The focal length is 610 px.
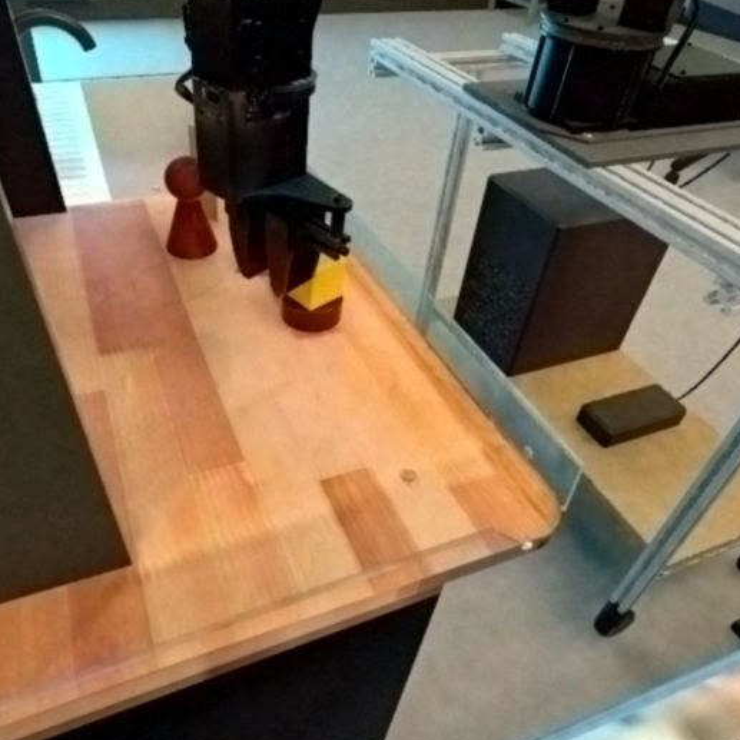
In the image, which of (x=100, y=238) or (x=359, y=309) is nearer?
(x=359, y=309)

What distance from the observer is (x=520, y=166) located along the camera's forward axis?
2034 mm

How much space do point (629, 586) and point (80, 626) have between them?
0.704 metres

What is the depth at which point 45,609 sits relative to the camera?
0.782 feet

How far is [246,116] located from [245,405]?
0.154 m

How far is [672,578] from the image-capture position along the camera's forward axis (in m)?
0.932

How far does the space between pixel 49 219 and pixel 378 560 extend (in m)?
0.378

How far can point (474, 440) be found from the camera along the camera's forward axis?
338 millimetres

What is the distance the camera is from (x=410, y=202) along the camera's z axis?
1759 millimetres

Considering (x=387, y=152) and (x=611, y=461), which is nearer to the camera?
(x=611, y=461)

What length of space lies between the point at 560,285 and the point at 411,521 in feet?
2.087

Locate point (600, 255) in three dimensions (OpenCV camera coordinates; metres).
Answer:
(0.305, -0.154, 0.850)

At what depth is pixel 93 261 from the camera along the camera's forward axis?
16.73 inches

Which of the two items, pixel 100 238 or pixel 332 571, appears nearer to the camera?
pixel 332 571

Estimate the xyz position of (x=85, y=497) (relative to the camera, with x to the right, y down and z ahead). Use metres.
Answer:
(-0.106, 0.047, 0.220)

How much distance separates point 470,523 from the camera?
0.298 metres

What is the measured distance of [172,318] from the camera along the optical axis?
386mm

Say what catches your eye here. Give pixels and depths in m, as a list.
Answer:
- dark red cylinder [322, 321]: 0.386 m
